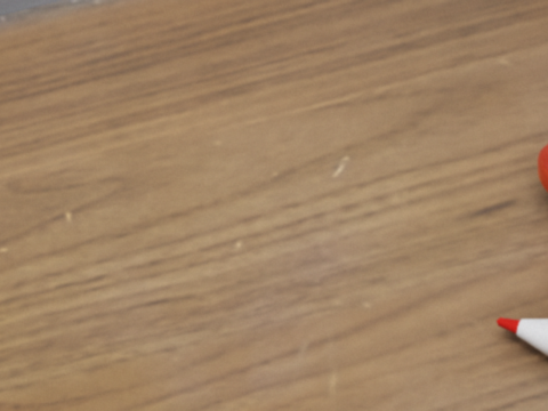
Prompt: Measure the straight-line distance from the spot at <520, 110> to the spot at <325, 260>. (in centimeters) Round it. Just the number.
Response: 8

Prompt: Distance of the spot at <520, 110> from the lens, in centimeters? Round it. Just the number.
Response: 86

Prompt: The spot at <360, 262> is how far from the camera, in centimeters? Round it. Just the number.
Response: 82

Prompt: What's the straight distance from the spot at <288, 293> over to the spot at <485, 10>, in centimeters? Round it. Just the number.
Response: 13

Prompt: What is the direct line distance between the spot at <129, 34> and the spot at <77, 313>, in centimeters? Round it. Just the number.
Response: 12

Prompt: Depth reading at the spot at <288, 293>, in centimeters? Round it. Just the number.
Response: 82

